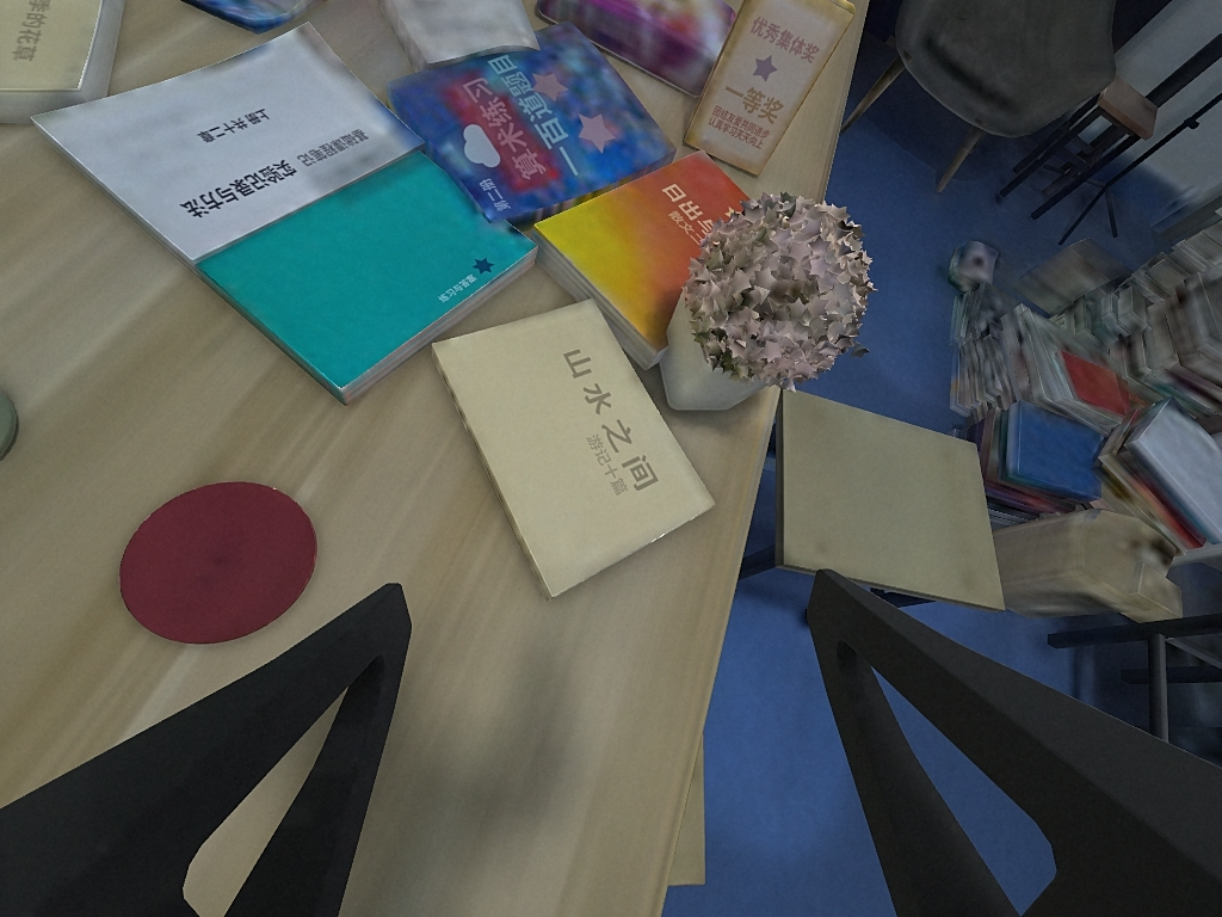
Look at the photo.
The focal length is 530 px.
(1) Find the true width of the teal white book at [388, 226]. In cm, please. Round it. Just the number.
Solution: 13
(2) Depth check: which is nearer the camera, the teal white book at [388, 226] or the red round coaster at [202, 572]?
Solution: red round coaster
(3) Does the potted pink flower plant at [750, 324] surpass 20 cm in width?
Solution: Nope.
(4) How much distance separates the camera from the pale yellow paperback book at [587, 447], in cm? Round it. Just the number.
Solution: 38
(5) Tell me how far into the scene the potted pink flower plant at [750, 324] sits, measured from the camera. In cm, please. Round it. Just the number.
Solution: 31
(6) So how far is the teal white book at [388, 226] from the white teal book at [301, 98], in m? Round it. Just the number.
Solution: 0.13
